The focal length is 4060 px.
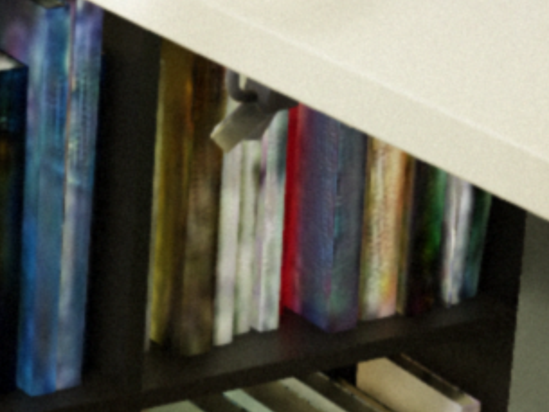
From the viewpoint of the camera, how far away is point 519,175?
1.815 meters

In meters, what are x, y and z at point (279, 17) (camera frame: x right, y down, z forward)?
(0.003, -0.091, 1.960)

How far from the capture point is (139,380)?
114.66 inches

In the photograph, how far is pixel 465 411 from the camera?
10.277 ft

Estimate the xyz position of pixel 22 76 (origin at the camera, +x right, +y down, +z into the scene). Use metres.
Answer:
(-0.174, -0.090, 2.807)

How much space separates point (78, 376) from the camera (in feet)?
9.559

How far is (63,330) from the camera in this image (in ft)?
9.484

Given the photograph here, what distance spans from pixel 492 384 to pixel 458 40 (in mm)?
1225

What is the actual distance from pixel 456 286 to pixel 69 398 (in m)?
0.355

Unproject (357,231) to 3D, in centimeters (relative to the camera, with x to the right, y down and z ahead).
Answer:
(6.1, 1.9, 301.1)

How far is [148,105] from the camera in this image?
9.291ft

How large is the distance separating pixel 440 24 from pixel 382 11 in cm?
3.2

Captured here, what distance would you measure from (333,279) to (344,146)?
107 mm

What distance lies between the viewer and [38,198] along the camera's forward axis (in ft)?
9.303

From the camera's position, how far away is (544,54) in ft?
6.294

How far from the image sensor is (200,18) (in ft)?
6.514
